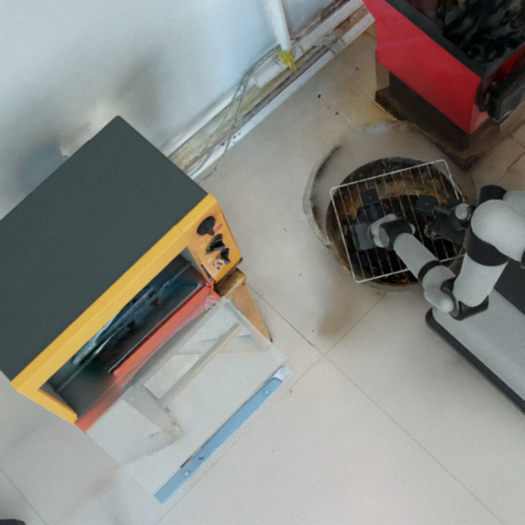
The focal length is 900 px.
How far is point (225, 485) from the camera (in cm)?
223.1
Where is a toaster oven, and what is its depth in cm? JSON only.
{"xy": [117, 210], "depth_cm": 169.0}
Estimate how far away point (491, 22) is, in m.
1.88
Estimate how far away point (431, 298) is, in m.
1.85
